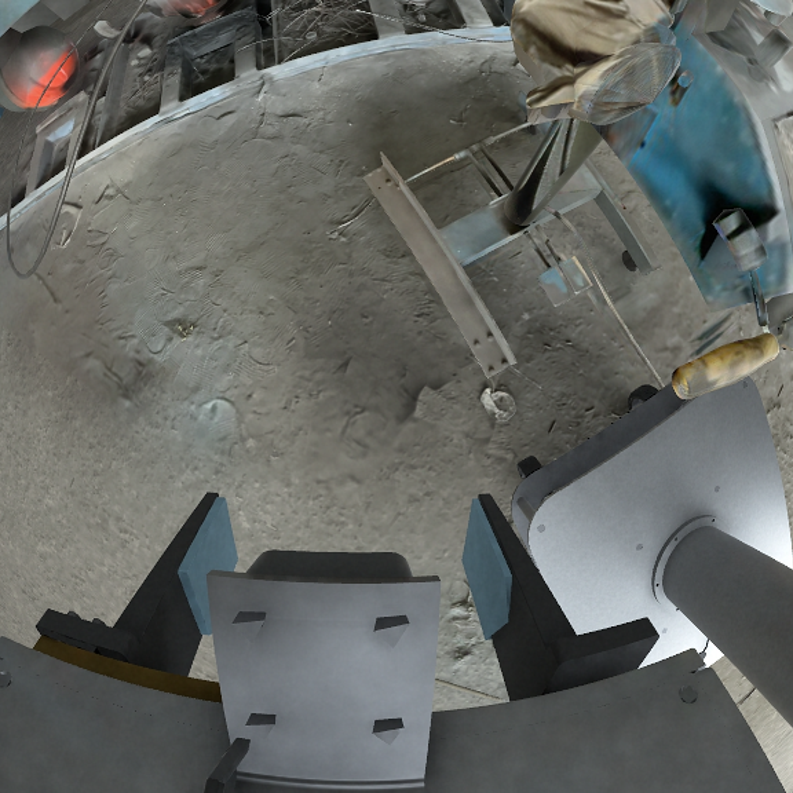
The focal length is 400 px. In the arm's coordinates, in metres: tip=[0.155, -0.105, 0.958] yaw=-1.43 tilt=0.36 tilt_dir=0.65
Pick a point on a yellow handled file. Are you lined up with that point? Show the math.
Yellow handled file: at (694, 377)
Going straight down, the gripper lands at: (423, 407)
Error right in the picture ≈ 0.212 m
Error up in the picture ≈ 0.058 m
Picture right, in the arm's axes = (cos(yaw), sin(yaw)) = (cos(-1.43), sin(-1.43)) = (0.140, -0.990)
Picture up, in the arm's axes = (-sin(yaw), cos(yaw)) = (0.990, 0.140)
Move = error right × picture right + error up × picture up = 0.212 × (0.140, -0.990) + 0.058 × (0.990, 0.140) = (0.087, -0.202) m
Goal = tip + move = (0.155, -0.105) + (0.087, -0.202) = (0.242, -0.307) m
Length of the move = √(0.087² + (-0.202)²) = 0.220 m
Lined up (within 0.02 m)? 0.220 ≥ 0.02, so no
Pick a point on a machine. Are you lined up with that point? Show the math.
Machine: at (733, 192)
Going straight down, the gripper lands at: (423, 407)
Error right in the picture ≈ 0.256 m
Error up in the picture ≈ 0.190 m
Picture right, in the arm's axes = (cos(yaw), sin(yaw)) = (cos(-1.43), sin(-1.43)) = (0.140, -0.990)
Picture up, in the arm's axes = (-sin(yaw), cos(yaw)) = (0.990, 0.140)
Move = error right × picture right + error up × picture up = 0.256 × (0.140, -0.990) + 0.190 × (0.990, 0.140) = (0.224, -0.227) m
Goal = tip + move = (0.155, -0.105) + (0.224, -0.227) = (0.379, -0.332) m
Length of the move = √(0.224² + (-0.227)²) = 0.319 m
Lined up (within 0.02 m)? 0.319 ≥ 0.02, so no
